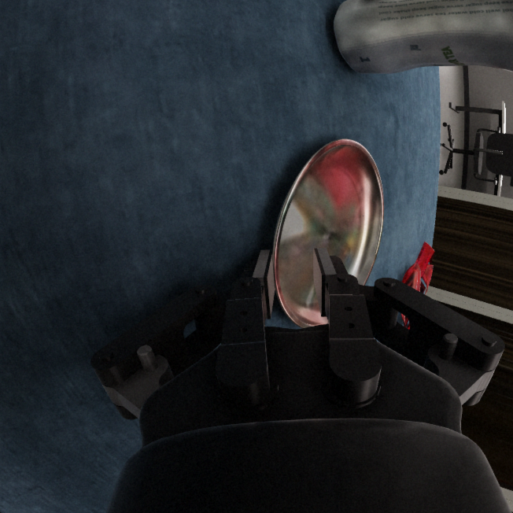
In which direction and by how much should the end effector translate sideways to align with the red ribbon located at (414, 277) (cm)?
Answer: right 15.1
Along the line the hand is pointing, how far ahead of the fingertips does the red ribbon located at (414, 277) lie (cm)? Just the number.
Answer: 15.6
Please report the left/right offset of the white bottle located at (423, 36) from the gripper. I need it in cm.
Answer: right 7.7
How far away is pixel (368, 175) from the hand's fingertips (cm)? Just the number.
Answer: 11.2
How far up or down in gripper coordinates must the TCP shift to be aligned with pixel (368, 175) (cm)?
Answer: up 4.3
